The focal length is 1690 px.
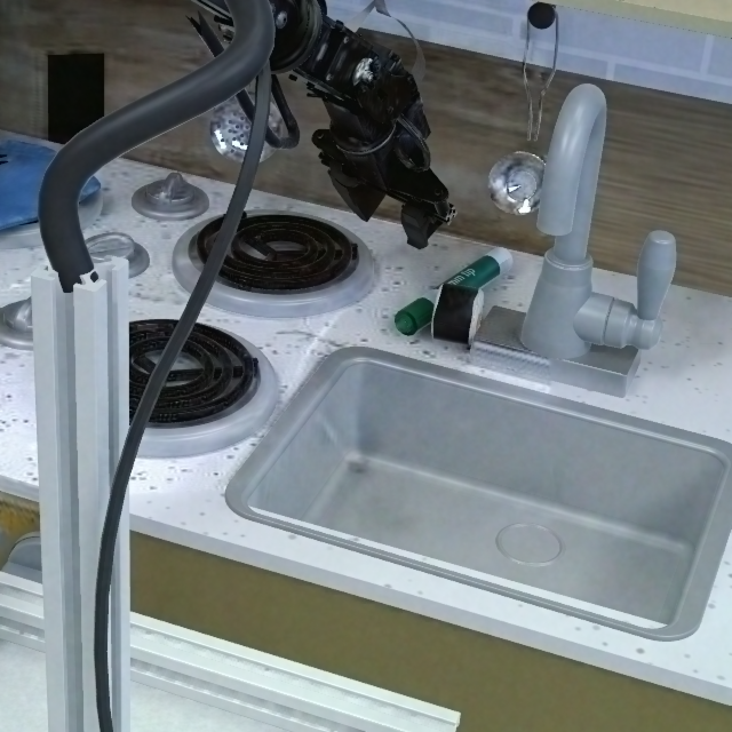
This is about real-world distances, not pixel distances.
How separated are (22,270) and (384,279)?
0.776ft

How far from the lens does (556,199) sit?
2.975 feet

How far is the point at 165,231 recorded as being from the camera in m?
1.157

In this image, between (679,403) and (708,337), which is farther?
(708,337)

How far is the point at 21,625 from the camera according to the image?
72.8cm

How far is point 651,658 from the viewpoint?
0.822 metres

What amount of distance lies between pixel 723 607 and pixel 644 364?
0.232 m

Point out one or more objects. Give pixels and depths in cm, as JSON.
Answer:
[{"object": "toy sushi roll", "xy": [456, 307], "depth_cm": 103.6}, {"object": "tap lever", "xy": [662, 267], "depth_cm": 98.1}, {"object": "tap spout", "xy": [581, 161], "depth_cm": 90.4}]

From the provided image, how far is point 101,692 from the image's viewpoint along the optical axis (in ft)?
1.655

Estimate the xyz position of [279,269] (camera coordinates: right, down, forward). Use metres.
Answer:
(-0.055, -0.062, 1.084)

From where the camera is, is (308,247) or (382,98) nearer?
(382,98)

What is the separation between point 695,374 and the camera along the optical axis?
1.048 m

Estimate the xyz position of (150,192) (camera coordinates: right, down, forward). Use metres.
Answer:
(-0.150, -0.121, 1.181)

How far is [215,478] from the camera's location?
921 millimetres

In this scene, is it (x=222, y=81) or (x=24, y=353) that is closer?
(x=222, y=81)

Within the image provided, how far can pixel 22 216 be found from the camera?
111.9cm

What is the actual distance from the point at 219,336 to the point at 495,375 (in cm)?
16.9

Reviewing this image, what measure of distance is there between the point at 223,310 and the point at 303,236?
0.289 feet
